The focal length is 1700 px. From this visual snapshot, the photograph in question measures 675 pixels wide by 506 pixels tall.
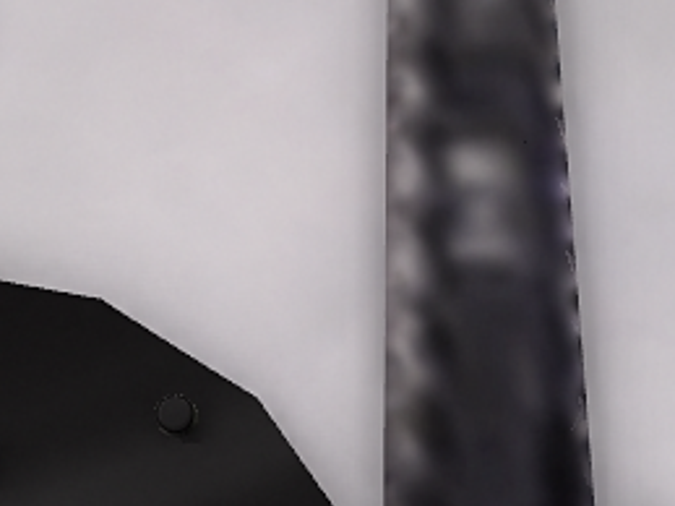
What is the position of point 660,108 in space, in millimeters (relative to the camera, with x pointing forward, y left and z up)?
(119, -22, 10)

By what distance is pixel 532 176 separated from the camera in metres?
0.115

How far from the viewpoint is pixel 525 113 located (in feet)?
0.381

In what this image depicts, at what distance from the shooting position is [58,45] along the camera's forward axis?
0.124m

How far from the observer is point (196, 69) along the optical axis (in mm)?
123

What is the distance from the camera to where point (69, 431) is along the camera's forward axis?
0.111 metres

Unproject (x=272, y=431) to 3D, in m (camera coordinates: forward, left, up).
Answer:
(0.111, 0.004, -0.012)

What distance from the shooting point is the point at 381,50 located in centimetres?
12.2

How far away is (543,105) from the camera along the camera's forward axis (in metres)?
0.116

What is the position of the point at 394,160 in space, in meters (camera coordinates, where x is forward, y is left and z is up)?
(0.116, -0.004, 0.006)

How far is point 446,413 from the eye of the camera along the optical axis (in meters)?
0.109

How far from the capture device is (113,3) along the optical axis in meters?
0.125
